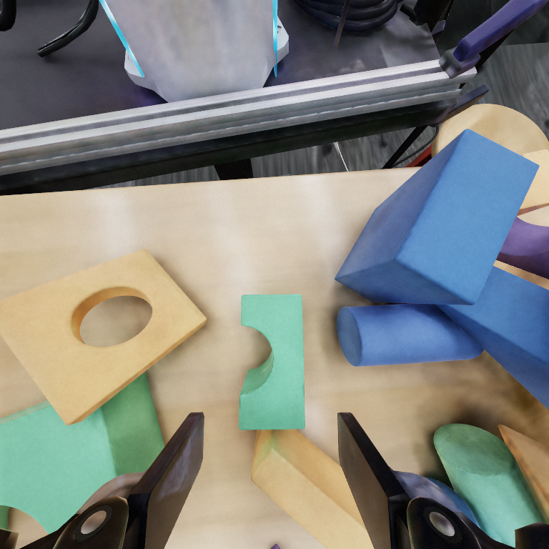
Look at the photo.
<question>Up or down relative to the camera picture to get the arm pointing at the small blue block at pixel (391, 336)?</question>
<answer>Up, in the image.</answer>
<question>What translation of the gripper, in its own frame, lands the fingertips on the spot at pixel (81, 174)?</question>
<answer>Shift 8.6 inches to the left, 7.9 inches up and 3.7 inches forward.</answer>
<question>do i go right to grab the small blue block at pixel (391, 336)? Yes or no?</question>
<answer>Yes.</answer>
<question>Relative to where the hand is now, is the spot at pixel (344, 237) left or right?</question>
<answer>Right, as far as I can tell.</answer>
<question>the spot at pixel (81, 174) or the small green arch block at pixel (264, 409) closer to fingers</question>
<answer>Nearer: the small green arch block at pixel (264, 409)</answer>
